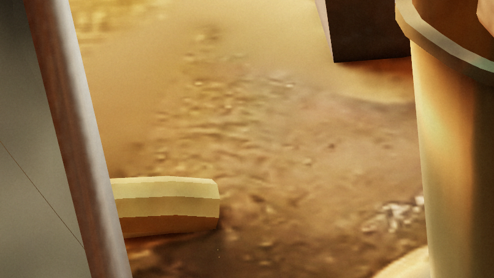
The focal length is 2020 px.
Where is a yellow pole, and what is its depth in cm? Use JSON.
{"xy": [174, 210], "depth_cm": 174.5}
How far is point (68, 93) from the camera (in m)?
1.193
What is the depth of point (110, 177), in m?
1.816
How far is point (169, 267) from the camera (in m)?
1.723
